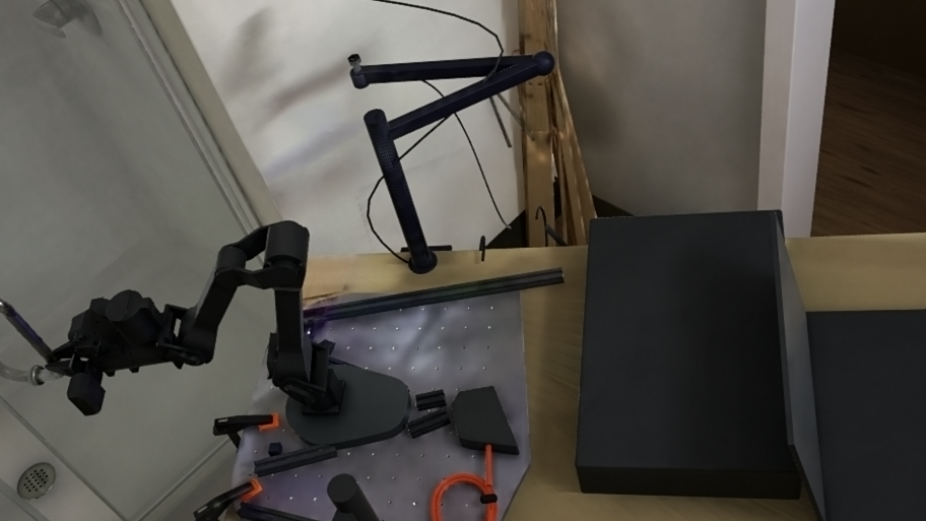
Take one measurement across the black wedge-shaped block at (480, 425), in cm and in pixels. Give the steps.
Physical span: about 7.9 cm
Edge pixels: (457, 433), (506, 417)
Span in pixels = sqrt((506 - 457)^2 + (433 - 417)^2) = 52 px
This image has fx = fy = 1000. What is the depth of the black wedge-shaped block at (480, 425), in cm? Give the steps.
Distance from the camera = focal length * physical span / span in pixels = 1000 * 7.9 / 52 = 151.9 cm
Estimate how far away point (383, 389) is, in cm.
160.4
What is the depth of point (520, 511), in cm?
145.9
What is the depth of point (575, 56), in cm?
233.7
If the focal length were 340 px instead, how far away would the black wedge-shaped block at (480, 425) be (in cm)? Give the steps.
Distance from the camera = focal length * physical span / span in pixels = 340 * 7.9 / 52 = 51.7 cm
